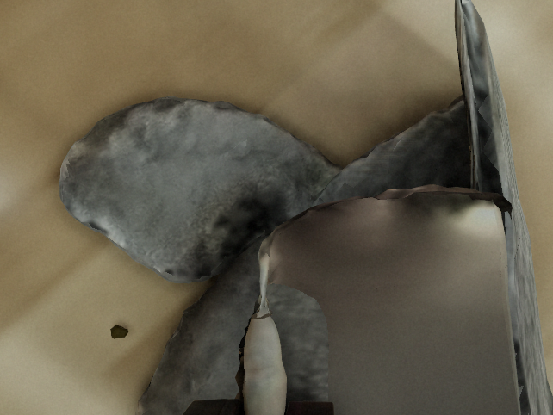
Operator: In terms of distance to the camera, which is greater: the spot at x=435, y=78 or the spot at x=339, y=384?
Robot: The spot at x=435, y=78
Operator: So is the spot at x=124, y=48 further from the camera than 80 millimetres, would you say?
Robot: Yes
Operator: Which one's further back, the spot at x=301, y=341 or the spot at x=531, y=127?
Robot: The spot at x=531, y=127
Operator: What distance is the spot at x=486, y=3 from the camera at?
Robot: 128 millimetres
